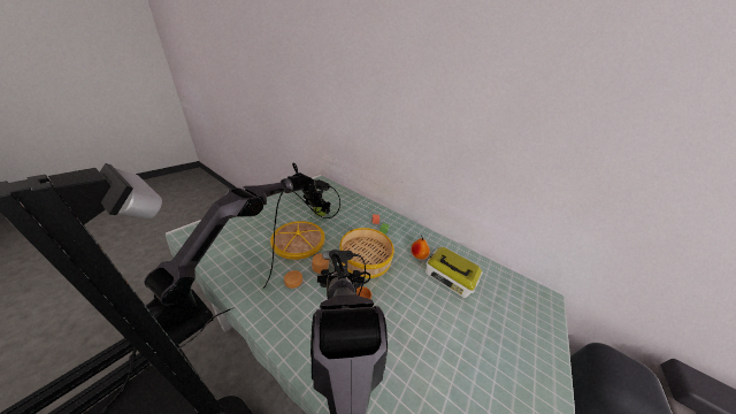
Question: For this image, determine the depth of point 344,411. Round it. Spell it out.
Answer: twenty-four centimetres

Question: Estimate the camera's range to the yellow rimmed steamer basket at 376,269. Round it. Spell it out.
Answer: eighty centimetres

Question: So how far away from us is the green lidded storage box at 468,278 in this picture? Round it. Spell it out.
Answer: seventy-seven centimetres

Question: Camera-to-point 465,223 range? Round it. Spell it out.
Answer: one hundred one centimetres

